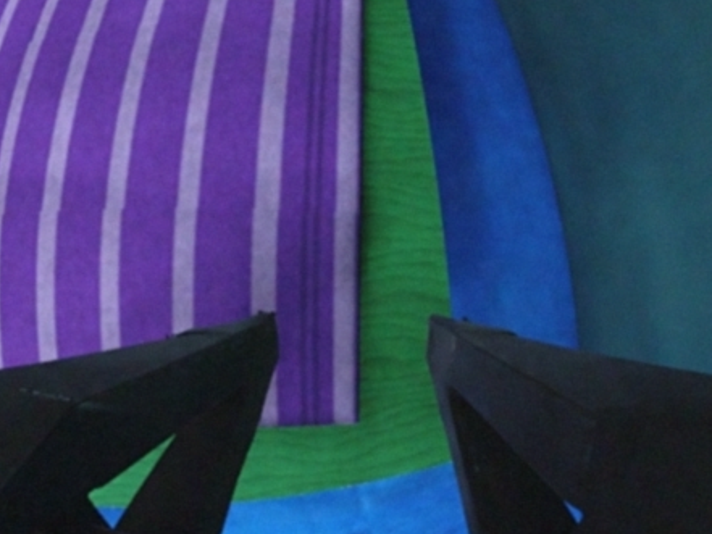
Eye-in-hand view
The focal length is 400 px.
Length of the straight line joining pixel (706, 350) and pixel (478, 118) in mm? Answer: ~207 mm
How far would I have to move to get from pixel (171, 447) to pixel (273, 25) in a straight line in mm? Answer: ~139 mm
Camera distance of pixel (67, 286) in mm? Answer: ~106 mm
